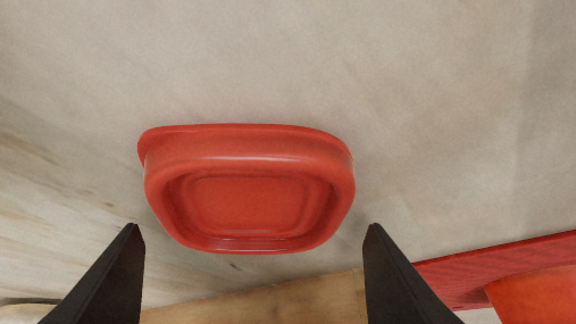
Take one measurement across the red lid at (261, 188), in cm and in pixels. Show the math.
Actual size ≈ 6.0 cm
Edge pixels: (143, 188), (355, 188)
Size in the image = 355 - 143 = 212 px
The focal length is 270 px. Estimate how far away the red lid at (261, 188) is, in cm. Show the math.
Depth = focal length × actual size / size in the image = 270 × 6.0 / 212 = 7.6 cm
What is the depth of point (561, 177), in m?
0.090
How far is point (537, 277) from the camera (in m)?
0.161
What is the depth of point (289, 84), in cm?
6.1
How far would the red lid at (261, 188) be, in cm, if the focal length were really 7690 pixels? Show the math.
Depth = focal length × actual size / size in the image = 7690 × 6.0 / 212 = 217.6 cm
